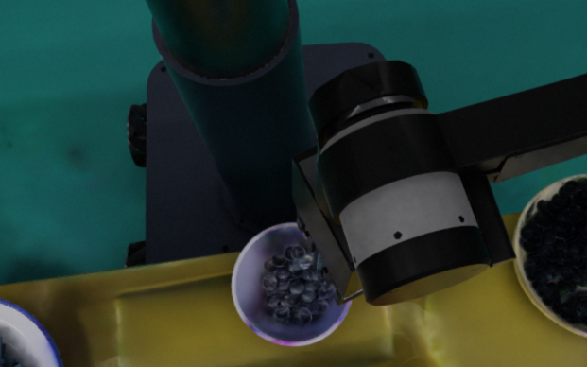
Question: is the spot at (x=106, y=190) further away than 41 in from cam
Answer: Yes

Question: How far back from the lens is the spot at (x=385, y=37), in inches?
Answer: Looking through the camera, the spot at (x=385, y=37) is about 66 in away.

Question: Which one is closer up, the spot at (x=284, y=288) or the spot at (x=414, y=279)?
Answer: Of the spot at (x=284, y=288) and the spot at (x=414, y=279), the shallower in depth is the spot at (x=414, y=279).

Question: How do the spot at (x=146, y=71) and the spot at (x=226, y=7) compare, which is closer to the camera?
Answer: In this photo, of the spot at (x=146, y=71) and the spot at (x=226, y=7), the one closer to the camera is the spot at (x=226, y=7).

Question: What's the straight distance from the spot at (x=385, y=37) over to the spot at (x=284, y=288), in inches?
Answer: The direct distance between the spot at (x=385, y=37) and the spot at (x=284, y=288) works out to 43 in.

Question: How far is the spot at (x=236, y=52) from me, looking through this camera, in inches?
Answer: The depth at the spot at (x=236, y=52) is 27 in.

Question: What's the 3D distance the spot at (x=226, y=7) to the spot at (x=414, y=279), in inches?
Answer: The direct distance between the spot at (x=226, y=7) and the spot at (x=414, y=279) works out to 15 in.

